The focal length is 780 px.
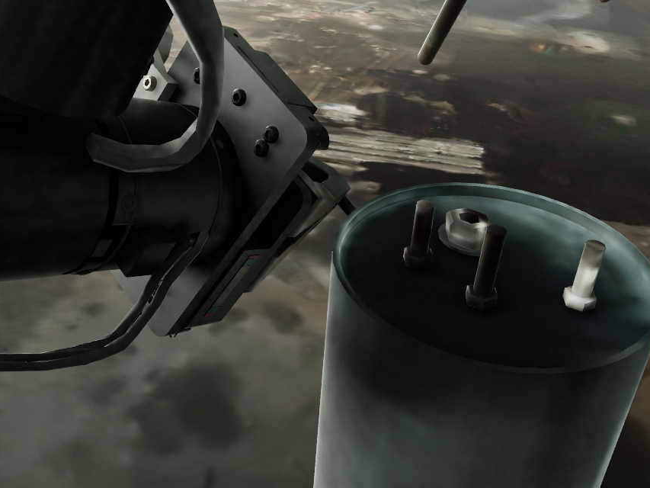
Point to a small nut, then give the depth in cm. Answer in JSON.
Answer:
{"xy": [464, 223], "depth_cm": 23.5}

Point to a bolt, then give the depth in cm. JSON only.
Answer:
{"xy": [423, 210], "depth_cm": 21.9}

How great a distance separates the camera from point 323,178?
1.152 ft

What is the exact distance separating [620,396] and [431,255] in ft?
0.210

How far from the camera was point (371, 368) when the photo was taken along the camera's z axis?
21.0 centimetres

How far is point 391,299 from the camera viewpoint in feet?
0.710

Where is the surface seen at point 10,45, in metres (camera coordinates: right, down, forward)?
(-0.069, -0.043, 0.172)

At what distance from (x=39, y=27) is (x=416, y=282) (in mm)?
118

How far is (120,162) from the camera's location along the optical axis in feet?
0.678

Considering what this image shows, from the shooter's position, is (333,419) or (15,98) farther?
(333,419)

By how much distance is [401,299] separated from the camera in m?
0.217

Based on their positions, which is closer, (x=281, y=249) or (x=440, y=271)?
(x=440, y=271)

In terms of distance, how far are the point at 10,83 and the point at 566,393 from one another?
0.495 feet

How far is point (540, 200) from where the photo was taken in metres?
0.263

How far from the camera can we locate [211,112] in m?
0.201

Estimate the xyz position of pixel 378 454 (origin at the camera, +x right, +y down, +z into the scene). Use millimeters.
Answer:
(15, 60, 222)

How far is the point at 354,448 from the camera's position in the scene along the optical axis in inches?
9.05

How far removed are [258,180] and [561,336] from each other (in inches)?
4.42
